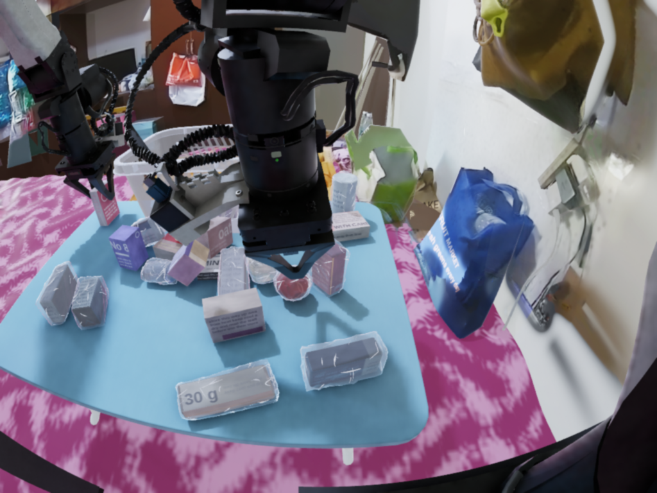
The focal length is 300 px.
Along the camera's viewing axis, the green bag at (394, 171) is 89 cm out.
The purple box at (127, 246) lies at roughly 34 cm from the camera.
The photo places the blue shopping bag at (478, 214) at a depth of 62 cm.
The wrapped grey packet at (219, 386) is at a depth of 23 cm.
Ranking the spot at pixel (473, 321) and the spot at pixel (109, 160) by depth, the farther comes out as the spot at pixel (473, 321).
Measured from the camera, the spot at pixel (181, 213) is 22 cm away.
